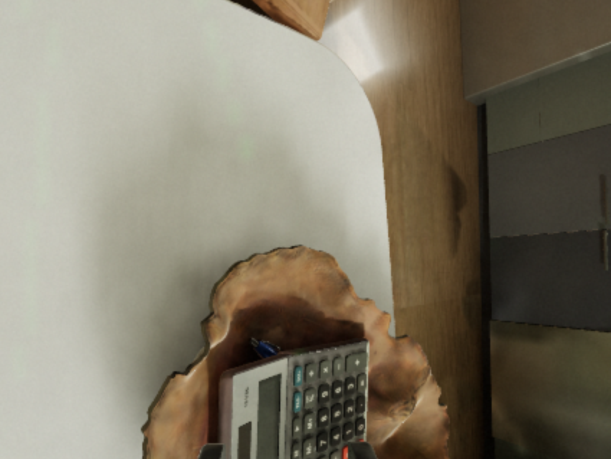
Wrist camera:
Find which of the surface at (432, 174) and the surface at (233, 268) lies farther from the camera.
The surface at (432, 174)

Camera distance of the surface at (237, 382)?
20 cm

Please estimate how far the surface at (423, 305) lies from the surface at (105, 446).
175 cm

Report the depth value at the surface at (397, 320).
162 cm

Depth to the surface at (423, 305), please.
177 cm

